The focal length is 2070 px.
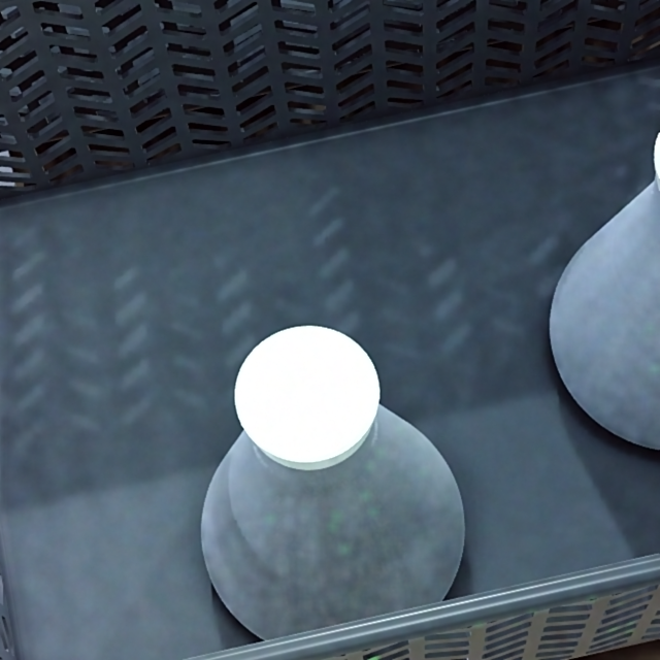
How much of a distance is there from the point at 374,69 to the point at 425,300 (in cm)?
8.1

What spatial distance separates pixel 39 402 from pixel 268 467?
0.160 meters

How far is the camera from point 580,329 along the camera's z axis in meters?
0.661

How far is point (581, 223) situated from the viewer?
2.365 feet

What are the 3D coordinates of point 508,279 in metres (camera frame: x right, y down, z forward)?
(0.062, -0.017, 0.714)

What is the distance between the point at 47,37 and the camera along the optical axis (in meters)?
0.648

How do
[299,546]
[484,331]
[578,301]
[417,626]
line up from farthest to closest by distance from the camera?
[484,331]
[578,301]
[299,546]
[417,626]

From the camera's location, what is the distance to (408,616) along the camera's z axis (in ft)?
1.789

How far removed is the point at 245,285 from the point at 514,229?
9.5cm

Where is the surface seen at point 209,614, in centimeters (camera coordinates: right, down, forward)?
(-3.9, 9.3, 67.6)

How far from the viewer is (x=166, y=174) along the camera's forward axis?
736 millimetres

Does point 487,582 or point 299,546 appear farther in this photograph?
point 487,582

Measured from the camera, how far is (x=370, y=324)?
2.333ft

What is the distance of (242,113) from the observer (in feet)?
2.348

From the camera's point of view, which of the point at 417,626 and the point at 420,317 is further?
the point at 420,317

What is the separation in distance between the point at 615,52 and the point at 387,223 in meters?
0.101

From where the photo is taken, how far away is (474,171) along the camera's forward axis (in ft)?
2.396

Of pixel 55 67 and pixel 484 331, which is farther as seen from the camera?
pixel 484 331

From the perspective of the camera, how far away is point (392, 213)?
72.6 cm

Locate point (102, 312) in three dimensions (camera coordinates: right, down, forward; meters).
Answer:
(-0.079, -0.006, 0.718)

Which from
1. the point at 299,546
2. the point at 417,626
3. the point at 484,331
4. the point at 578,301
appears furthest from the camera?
the point at 484,331

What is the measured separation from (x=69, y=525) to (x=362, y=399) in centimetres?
17.6

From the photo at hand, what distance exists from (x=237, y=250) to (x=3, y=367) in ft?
0.297
